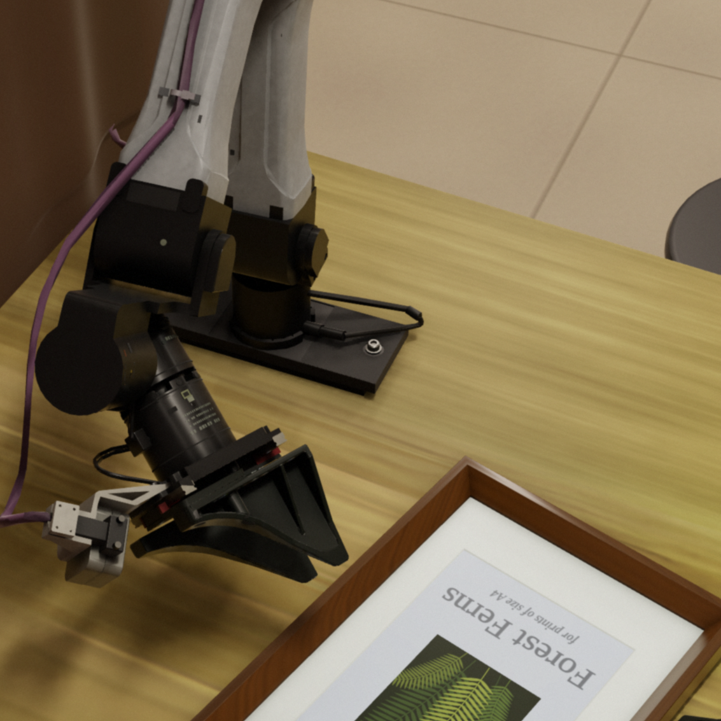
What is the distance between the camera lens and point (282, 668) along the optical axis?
1.219 meters

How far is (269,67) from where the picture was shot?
1.265m

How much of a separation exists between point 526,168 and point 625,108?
24.1 cm

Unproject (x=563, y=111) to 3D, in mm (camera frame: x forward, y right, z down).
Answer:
(2976, 334, -409)

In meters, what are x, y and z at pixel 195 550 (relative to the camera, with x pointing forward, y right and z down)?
(1.188, -0.108, 0.124)

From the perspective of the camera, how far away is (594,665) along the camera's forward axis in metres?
1.227

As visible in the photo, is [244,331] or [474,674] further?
[244,331]

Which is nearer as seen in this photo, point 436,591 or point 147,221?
point 147,221

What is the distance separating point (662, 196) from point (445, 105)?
0.405 metres

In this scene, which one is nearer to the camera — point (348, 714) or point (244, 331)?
point (348, 714)

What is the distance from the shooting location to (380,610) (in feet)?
4.141

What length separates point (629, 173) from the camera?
2.858 meters

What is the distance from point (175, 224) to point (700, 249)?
996 millimetres

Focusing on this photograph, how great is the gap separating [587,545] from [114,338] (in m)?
0.401

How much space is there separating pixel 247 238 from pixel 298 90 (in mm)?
120

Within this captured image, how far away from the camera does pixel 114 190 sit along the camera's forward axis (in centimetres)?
113.8

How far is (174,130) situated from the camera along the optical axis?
3.737 ft

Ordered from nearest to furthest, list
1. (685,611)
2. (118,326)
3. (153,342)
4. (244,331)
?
(118,326) → (153,342) → (685,611) → (244,331)

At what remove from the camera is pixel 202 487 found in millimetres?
1158

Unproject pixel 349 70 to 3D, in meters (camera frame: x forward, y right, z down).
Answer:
(3.051, -0.018, -0.488)

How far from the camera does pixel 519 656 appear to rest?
1.233m

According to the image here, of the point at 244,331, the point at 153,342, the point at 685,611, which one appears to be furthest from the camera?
the point at 244,331

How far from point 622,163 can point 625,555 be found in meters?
1.679
